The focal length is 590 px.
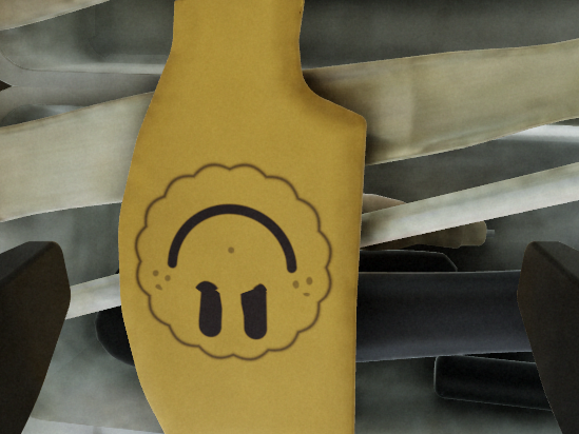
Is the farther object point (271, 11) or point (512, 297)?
point (512, 297)

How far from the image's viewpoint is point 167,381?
15.0cm

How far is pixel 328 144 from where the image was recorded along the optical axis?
5.22 inches

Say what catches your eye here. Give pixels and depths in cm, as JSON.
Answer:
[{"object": "large spatula", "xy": [207, 334], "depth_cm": 14.6}, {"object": "pale wooden spoon", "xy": [541, 190], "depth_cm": 13.4}]

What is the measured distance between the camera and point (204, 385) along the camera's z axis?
0.15m

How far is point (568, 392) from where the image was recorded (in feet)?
0.23

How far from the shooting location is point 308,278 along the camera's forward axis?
0.455 feet

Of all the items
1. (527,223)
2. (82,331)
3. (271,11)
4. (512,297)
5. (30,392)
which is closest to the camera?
(30,392)

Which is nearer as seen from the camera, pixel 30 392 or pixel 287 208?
pixel 30 392

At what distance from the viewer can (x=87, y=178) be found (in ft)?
0.51

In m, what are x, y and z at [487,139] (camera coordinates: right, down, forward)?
(0.047, -0.018, 0.136)

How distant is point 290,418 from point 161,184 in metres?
0.07

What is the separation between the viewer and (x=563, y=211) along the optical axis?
184 mm

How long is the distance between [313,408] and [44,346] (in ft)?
0.27

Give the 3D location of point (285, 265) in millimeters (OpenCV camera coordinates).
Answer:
(-1, 12, 139)

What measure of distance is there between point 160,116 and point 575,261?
0.321 feet

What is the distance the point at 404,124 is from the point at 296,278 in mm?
45

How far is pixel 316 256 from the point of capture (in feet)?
0.45
